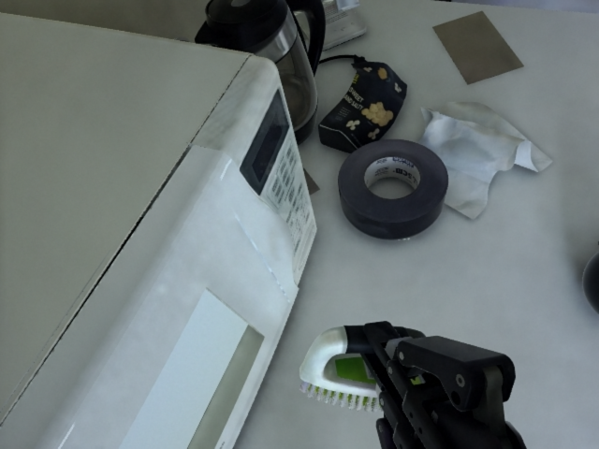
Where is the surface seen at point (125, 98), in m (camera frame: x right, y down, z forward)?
(-0.138, -0.100, 0.288)

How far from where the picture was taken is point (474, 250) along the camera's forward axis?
0.503m

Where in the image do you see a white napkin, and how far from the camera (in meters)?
(460, 141), 0.543 meters

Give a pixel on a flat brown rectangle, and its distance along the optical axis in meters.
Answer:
(467, 35), 0.698 meters

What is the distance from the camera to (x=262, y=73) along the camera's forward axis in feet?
0.911

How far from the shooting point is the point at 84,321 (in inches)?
7.97

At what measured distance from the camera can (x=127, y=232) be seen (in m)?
0.228

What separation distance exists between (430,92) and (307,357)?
0.554 meters

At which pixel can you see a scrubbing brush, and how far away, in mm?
[329,356], 261 mm

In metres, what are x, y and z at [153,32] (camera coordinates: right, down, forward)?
(-0.264, -0.349, 0.660)

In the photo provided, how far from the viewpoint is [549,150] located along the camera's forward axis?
55.6 cm

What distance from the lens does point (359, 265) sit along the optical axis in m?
0.519

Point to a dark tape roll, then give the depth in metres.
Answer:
[356,178], 0.525 metres

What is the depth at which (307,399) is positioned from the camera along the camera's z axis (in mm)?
449

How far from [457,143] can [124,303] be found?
509 millimetres

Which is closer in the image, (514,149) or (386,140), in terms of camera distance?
(514,149)

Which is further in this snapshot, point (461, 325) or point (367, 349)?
point (461, 325)

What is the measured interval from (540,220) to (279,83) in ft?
1.397

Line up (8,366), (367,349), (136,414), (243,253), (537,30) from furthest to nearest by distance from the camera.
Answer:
(537,30)
(243,253)
(367,349)
(136,414)
(8,366)

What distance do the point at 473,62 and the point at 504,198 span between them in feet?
0.955

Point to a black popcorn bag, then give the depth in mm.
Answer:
(353, 126), 582 mm

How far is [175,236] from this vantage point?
0.221m
